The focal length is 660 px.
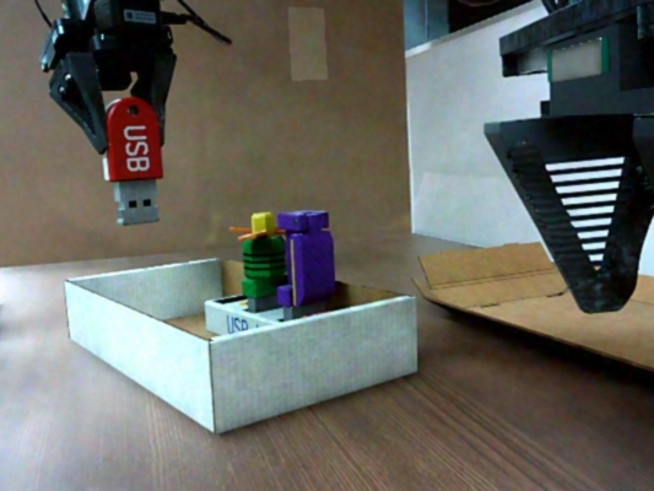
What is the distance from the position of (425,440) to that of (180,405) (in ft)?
0.53

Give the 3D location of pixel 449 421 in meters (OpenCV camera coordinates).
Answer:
(0.075, 0.108, 0.408)

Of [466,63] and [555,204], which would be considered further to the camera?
[466,63]

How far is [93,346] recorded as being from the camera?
57.6cm

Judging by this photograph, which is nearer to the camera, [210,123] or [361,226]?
[210,123]

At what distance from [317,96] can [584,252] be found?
109.4 cm

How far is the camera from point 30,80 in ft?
3.67

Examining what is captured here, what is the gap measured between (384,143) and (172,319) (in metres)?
0.77

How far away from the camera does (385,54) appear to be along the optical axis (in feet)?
4.37

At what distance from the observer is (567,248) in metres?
0.24

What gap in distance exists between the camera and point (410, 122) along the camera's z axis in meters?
1.35

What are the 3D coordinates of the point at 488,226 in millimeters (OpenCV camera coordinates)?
(270, -32, 1111)

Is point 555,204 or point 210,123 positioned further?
point 210,123

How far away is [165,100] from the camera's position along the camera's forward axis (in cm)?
57.1

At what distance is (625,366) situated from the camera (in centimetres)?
45.9

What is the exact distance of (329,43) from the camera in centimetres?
129.2

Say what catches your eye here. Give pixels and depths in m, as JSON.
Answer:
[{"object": "propeller", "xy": [261, 222], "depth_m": 0.572}, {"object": "box", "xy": [209, 382], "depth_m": 0.396}, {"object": "lamp", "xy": [304, 241], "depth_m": 0.516}, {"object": "usb stick", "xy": [130, 130], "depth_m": 0.550}]

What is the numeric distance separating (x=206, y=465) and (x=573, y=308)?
443 mm
